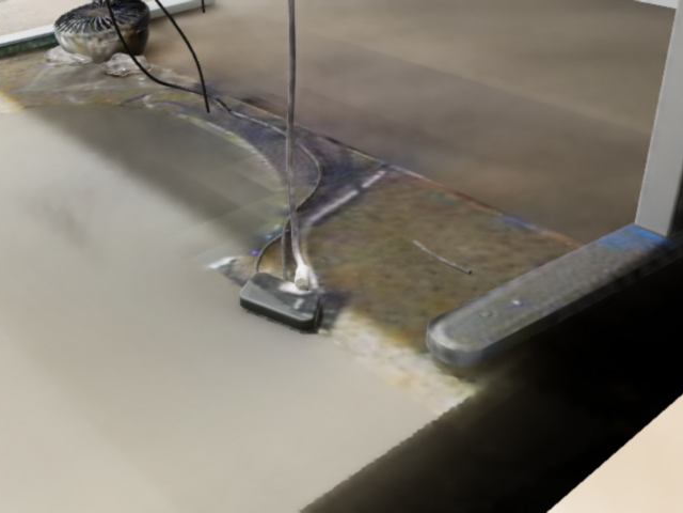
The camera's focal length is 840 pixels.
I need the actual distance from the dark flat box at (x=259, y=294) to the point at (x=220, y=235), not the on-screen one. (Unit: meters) 0.182 meters.
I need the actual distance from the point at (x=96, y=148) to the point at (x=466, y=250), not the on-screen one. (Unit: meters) 0.664 meters.
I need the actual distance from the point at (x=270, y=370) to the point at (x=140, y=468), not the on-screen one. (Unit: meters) 0.179 meters.
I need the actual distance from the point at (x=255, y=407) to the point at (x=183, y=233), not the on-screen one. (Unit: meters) 0.376 meters.
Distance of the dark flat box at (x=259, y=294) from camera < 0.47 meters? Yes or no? No.
